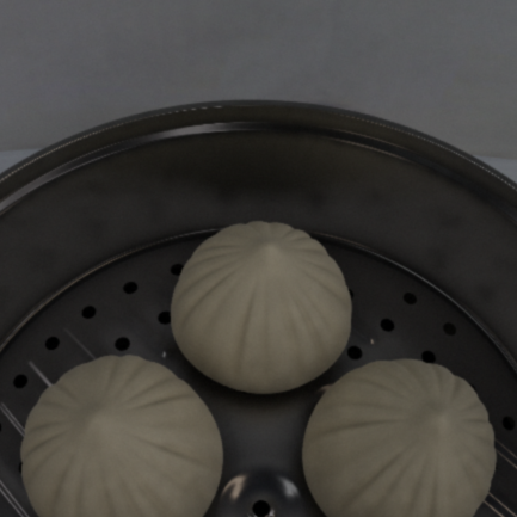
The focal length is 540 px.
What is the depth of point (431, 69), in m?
0.43
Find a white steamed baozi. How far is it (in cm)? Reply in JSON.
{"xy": [223, 322], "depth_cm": 20.1}
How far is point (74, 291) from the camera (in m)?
0.25
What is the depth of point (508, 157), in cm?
52.2
